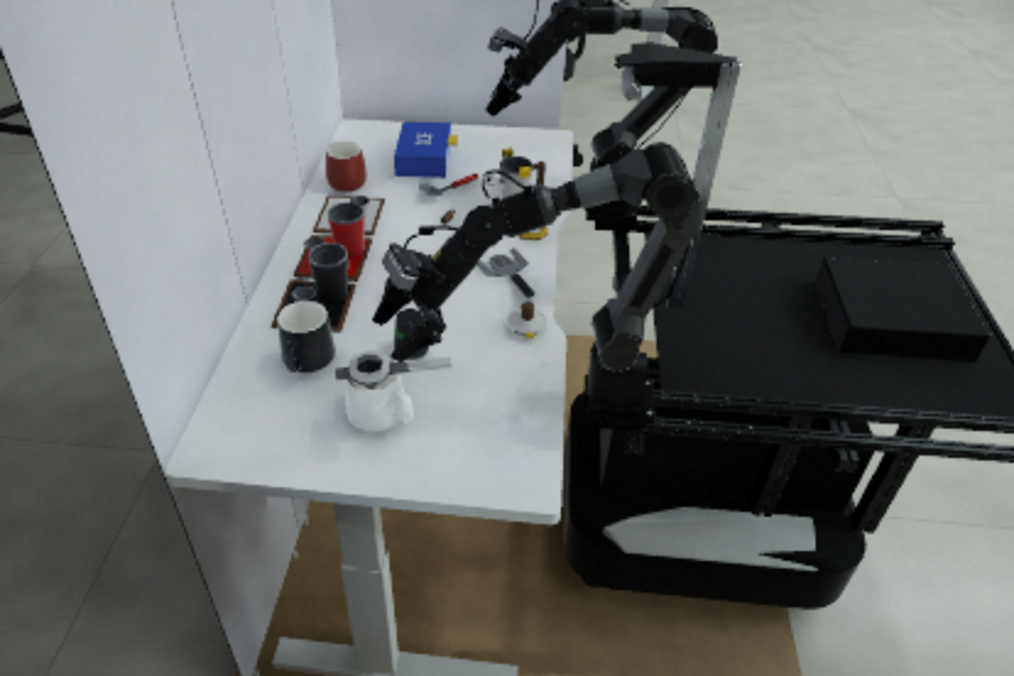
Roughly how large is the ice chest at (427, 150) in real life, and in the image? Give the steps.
Physical size: about 12.9 cm
Edge pixels: (394, 150), (450, 150)
Size in the image = 450 - 394 = 56 px
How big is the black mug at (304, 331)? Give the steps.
Physical size: about 12.4 cm
Edge pixels: (302, 301), (309, 372)
Size in the image = sqrt((309 - 302)^2 + (372 - 301)^2) = 71 px
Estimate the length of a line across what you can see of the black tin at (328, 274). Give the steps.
Physical size: about 11.1 cm
Edge pixels: (328, 243), (328, 303)
Size in the image = 303 - 243 = 60 px
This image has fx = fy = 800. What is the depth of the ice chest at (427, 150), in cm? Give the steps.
Distance from the camera = focal length * physical size / size in the image = 800 * 12.9 / 56 = 184.3 cm
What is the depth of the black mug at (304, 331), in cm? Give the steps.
Distance from the camera = focal length * physical size / size in the image = 800 * 12.4 / 71 = 139.7 cm
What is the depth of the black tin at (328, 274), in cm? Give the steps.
Distance from the camera = focal length * physical size / size in the image = 800 * 11.1 / 60 = 148.0 cm
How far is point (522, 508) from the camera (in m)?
1.154
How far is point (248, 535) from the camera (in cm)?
161.9
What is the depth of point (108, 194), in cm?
100.3
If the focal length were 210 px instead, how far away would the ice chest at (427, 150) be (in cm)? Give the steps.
Distance from the camera = focal length * physical size / size in the image = 210 * 12.9 / 56 = 48.4 cm
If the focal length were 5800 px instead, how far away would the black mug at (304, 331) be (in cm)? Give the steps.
Distance from the camera = focal length * physical size / size in the image = 5800 * 12.4 / 71 = 1013.0 cm
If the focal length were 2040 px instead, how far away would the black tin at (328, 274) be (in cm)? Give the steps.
Distance from the camera = focal length * physical size / size in the image = 2040 * 11.1 / 60 = 377.4 cm
